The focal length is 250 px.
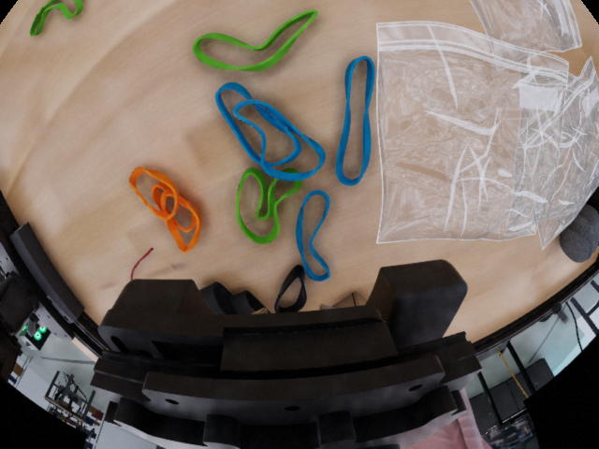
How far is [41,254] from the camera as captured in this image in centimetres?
18.3

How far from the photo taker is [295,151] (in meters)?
0.142

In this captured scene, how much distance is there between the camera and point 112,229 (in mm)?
177

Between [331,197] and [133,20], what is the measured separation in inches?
7.43

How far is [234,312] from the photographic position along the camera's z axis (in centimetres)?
21.9

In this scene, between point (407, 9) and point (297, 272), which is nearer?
point (407, 9)

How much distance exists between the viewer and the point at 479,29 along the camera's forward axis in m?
0.100

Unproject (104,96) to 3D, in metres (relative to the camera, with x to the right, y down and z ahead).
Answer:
(-0.139, -0.091, 0.122)

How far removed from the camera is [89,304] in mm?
235

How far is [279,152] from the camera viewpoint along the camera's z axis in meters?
0.150

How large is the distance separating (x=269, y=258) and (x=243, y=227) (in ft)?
0.132

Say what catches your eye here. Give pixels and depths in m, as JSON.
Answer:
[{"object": "green rubber band", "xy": [272, 208], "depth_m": 0.163}, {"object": "orange rubber bands", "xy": [180, 242], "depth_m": 0.163}, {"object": "black rubber band", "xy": [301, 302], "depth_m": 0.205}, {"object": "blue rubber band", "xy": [346, 125], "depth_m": 0.137}, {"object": "clear plastic bag", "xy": [489, 137], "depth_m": 0.115}, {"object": "orange rubber band", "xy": [158, 177], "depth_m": 0.148}]

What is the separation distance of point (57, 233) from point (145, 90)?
197 millimetres

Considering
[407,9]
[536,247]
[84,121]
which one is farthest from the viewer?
[536,247]

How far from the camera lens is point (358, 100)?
0.134 meters

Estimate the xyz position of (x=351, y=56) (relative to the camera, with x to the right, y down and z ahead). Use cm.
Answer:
(3.0, -9.8, 12.0)

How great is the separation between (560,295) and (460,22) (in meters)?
0.455

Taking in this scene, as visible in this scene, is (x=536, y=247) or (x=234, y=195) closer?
(x=234, y=195)
